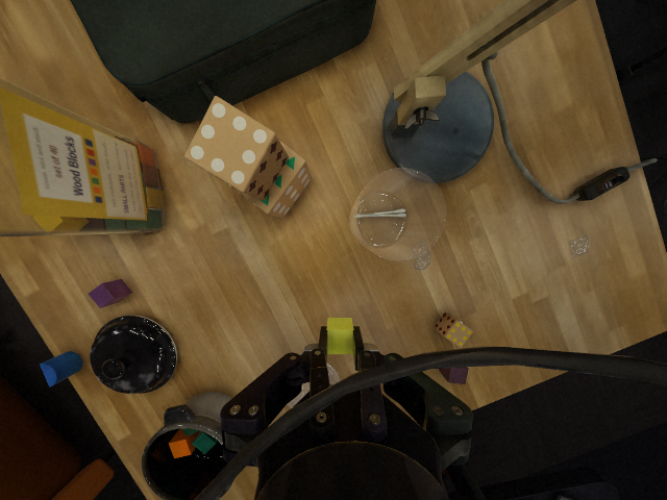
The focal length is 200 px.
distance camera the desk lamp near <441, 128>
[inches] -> 10.3in
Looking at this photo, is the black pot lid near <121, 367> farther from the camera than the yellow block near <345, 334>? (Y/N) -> Y
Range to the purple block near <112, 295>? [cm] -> 26.8cm
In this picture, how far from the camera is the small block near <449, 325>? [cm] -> 27.5cm
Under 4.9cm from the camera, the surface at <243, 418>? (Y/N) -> N
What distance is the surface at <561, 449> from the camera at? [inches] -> 45.7in
